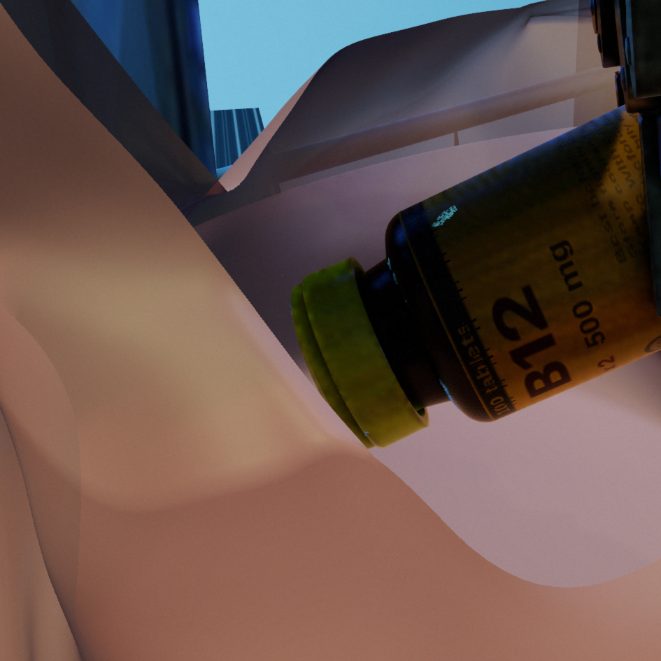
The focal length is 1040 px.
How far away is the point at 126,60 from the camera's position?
1016 mm

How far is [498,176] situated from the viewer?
207 mm

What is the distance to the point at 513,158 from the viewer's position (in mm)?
213

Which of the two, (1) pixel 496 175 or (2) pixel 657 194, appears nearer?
(2) pixel 657 194

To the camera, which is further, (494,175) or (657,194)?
(494,175)

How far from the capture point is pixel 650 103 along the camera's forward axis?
0.173m

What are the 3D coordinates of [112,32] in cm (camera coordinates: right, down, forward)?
(-21.3, -29.1, 101.8)

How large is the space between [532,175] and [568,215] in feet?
0.041

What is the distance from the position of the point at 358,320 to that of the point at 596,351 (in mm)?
47

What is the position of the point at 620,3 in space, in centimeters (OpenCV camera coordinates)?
(4.7, -5.3, 17.1)

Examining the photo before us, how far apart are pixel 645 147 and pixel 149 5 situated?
857 mm

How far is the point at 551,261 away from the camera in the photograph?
0.194 meters

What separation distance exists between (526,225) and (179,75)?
0.859 meters

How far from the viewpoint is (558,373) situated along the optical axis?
20.3 cm

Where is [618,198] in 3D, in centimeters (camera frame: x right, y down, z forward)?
(5.3, -2.4, 19.2)

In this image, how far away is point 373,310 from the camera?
21.0cm

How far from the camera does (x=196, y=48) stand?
1008 mm

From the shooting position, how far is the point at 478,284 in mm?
196

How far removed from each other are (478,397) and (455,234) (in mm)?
32

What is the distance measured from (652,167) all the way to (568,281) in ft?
0.085
